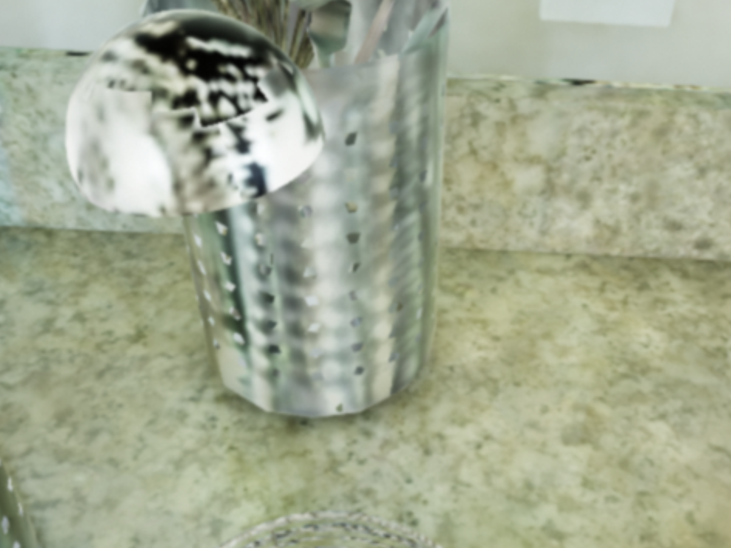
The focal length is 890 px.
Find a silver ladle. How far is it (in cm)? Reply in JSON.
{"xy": [206, 144], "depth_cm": 19.8}
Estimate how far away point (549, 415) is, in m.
0.433
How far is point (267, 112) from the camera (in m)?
0.204
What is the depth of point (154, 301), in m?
0.486
